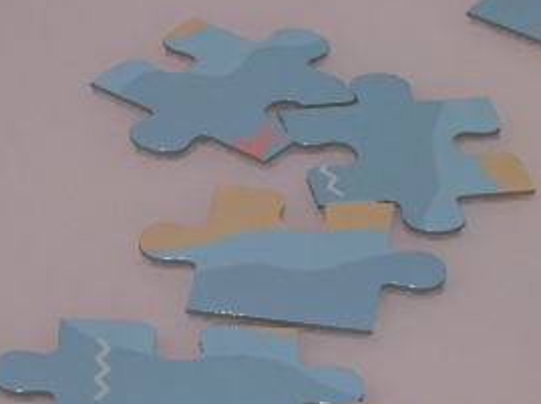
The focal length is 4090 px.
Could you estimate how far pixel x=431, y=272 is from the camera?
Approximately 489 millimetres.
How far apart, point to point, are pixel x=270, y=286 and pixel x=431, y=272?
Approximately 20 millimetres.
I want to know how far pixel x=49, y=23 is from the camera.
Approximately 536 millimetres.
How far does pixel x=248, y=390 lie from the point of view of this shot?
Approximately 466 millimetres.
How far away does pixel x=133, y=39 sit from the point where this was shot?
Approximately 533 millimetres.
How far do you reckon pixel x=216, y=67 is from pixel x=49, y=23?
Approximately 25 millimetres.
